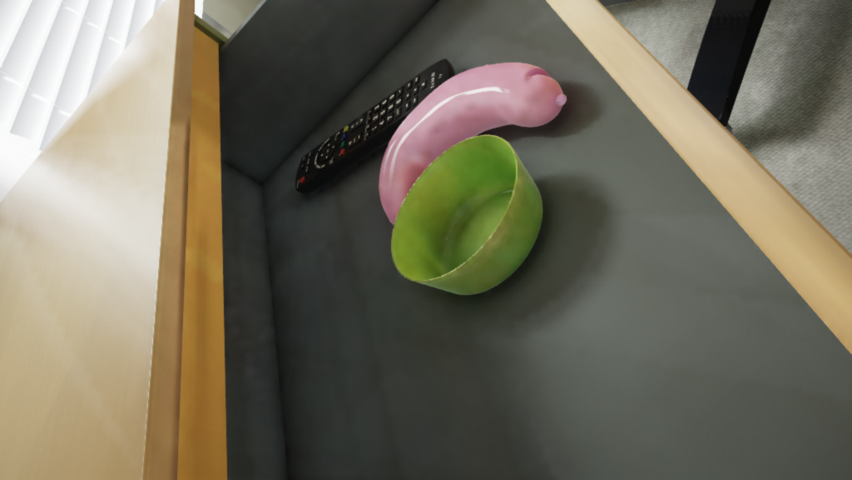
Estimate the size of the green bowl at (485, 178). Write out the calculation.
Real span ≈ 11.8 cm
Edges: (410, 279), (524, 166)
Span in the image = √((524 - 410)² + (279 - 166)²) = 161 px
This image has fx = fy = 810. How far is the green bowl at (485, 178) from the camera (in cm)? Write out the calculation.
Depth = focal length · real span / span in the image = 810 · 11.8 / 161 = 59.4 cm
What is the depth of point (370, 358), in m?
0.636
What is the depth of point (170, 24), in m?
0.757
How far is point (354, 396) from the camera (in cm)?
62.7
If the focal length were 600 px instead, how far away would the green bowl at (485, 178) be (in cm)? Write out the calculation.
Depth = focal length · real span / span in the image = 600 · 11.8 / 161 = 44.0 cm
